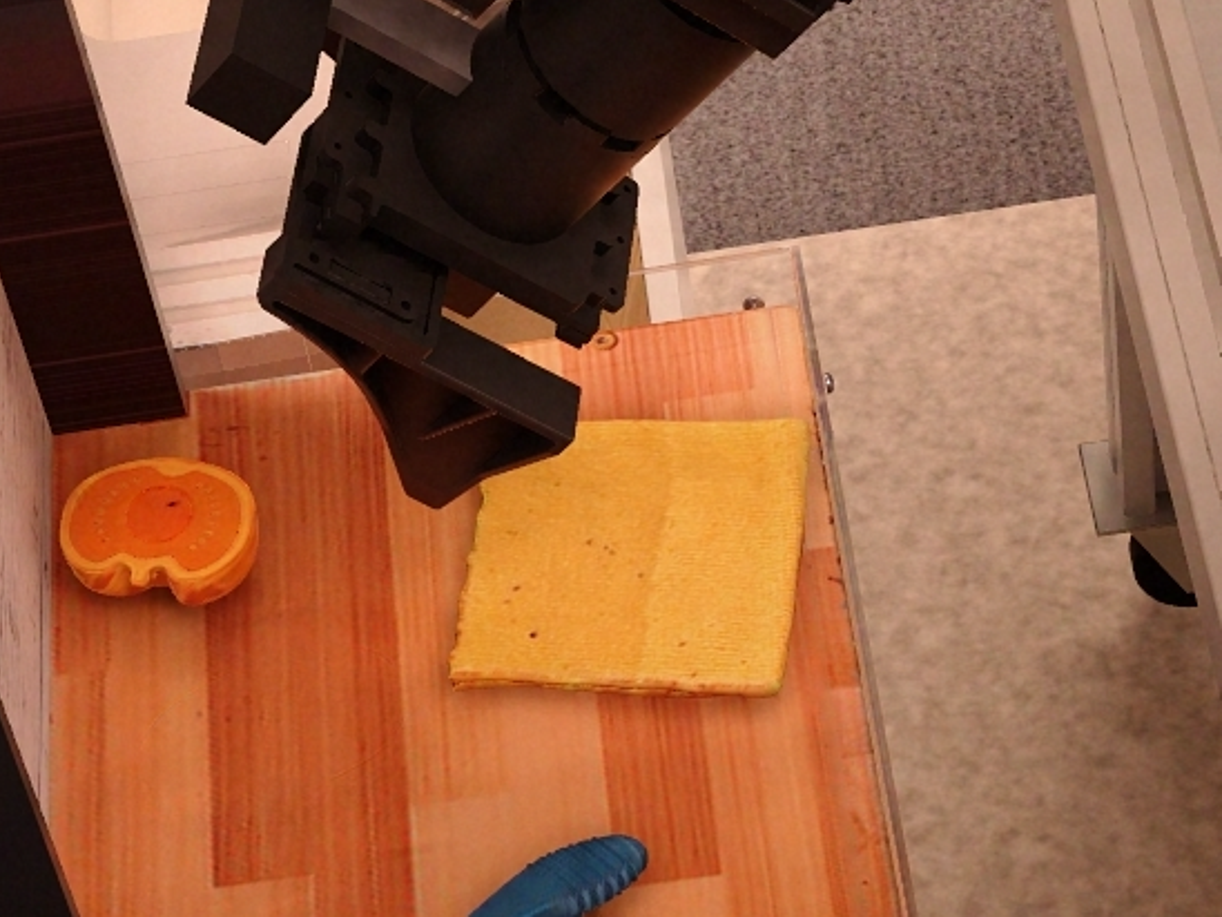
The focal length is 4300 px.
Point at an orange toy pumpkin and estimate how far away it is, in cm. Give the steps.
Location: (175, 520)
Edge pixels: (62, 516), (258, 539)
Apparent size = √((258 − 62)² + (539 − 516)²) = 197 px
Actual size ≈ 6.5 cm
Distance from the camera = focal length × actual size / apparent size = 4300 × 6.5 / 197 = 141.9 cm
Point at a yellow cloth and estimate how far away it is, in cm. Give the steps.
Location: (696, 505)
Edge pixels: (471, 549), (800, 559)
Apparent size = √((800 − 471)² + (559 − 549)²) = 329 px
Actual size ≈ 10.4 cm
Distance from the camera = focal length × actual size / apparent size = 4300 × 10.4 / 329 = 135.9 cm
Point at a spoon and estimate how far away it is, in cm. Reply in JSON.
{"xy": [563, 889], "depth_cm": 124.8}
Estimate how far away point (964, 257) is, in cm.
214.0
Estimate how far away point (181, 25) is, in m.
1.629
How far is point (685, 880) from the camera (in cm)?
126.6
